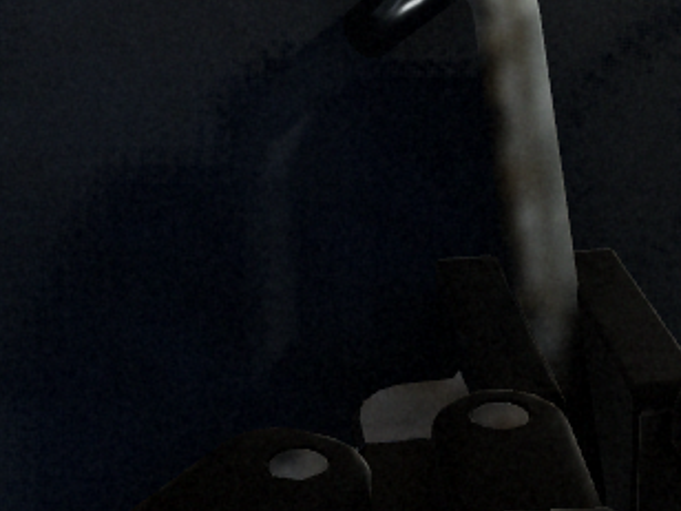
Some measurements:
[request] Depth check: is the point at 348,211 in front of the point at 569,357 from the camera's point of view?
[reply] no
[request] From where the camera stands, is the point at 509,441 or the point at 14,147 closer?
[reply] point at 509,441
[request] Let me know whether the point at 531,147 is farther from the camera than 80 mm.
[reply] yes
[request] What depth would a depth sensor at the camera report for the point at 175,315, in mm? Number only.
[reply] 161
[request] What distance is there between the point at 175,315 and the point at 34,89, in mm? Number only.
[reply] 29
